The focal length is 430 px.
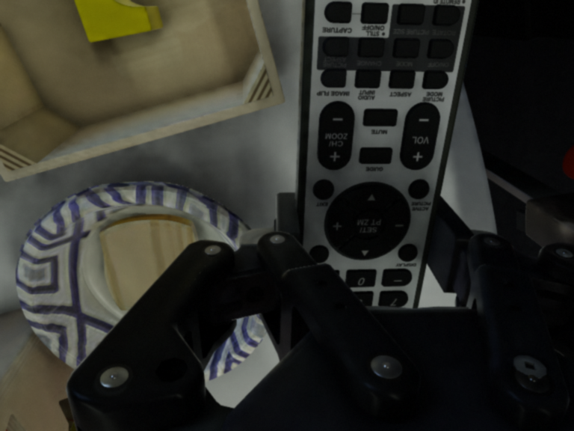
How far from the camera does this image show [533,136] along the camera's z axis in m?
1.08

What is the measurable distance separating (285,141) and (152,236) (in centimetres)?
10.2

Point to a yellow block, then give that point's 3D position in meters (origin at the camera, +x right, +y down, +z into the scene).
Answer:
(124, 22), at (-0.073, -0.087, 0.194)

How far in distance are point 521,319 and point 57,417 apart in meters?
0.28

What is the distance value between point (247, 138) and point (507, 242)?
0.17 metres

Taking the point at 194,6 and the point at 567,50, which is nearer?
the point at 194,6

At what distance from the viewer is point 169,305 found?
9.5 cm

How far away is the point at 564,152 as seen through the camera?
110.7cm

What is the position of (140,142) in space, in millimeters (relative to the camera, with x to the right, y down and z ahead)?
(-65, -32, 190)

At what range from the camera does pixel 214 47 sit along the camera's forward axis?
0.23 m

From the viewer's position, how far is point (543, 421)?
0.07 metres

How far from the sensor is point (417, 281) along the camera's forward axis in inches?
6.44

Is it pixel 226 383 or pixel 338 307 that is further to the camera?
pixel 226 383

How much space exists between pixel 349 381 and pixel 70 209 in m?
0.20

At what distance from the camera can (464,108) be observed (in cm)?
26.0

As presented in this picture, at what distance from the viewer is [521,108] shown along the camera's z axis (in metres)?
1.04

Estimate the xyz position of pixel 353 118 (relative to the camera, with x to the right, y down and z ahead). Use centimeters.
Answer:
(2.0, -3.0, 13.2)
